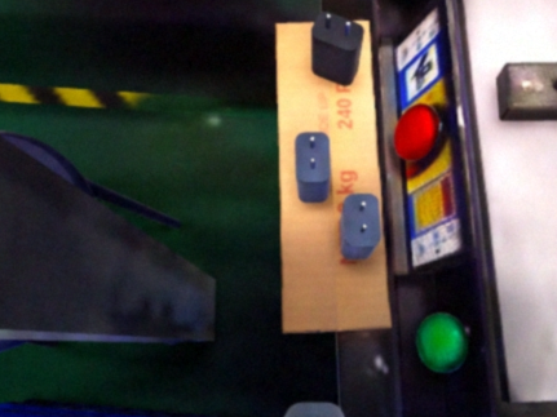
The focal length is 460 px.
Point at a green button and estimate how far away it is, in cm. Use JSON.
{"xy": [441, 329], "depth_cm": 29.8}
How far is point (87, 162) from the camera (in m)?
1.127
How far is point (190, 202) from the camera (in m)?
1.110
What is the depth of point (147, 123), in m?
1.149
